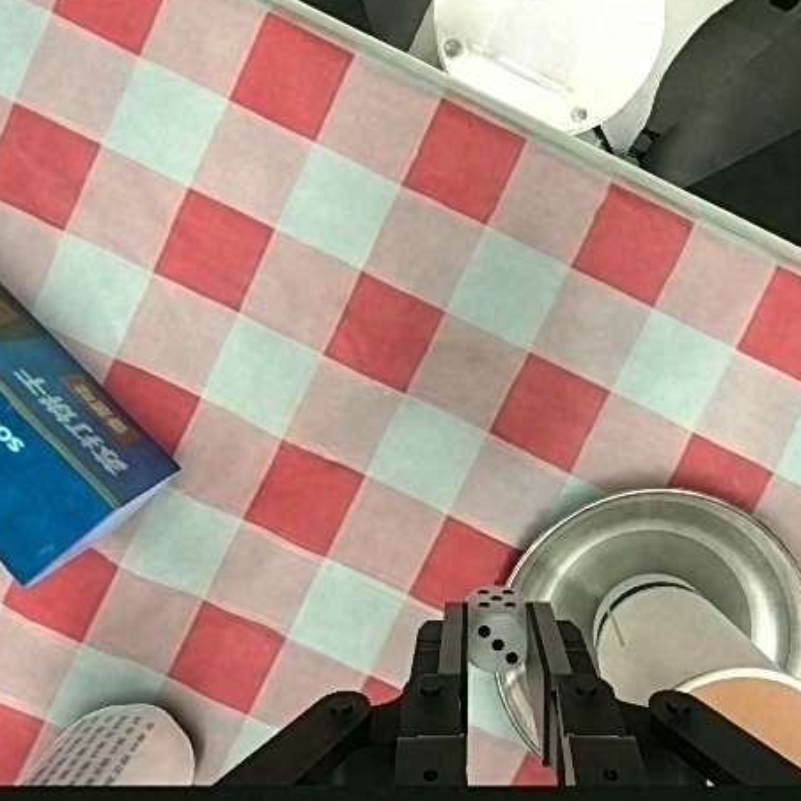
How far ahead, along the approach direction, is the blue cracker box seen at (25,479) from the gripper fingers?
5.2 cm

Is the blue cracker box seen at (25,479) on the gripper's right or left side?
left

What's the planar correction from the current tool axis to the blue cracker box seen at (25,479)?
left by 16.7 cm, then up by 3.2 cm

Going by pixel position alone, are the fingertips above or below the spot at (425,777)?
above

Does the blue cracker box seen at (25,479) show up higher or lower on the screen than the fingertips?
higher

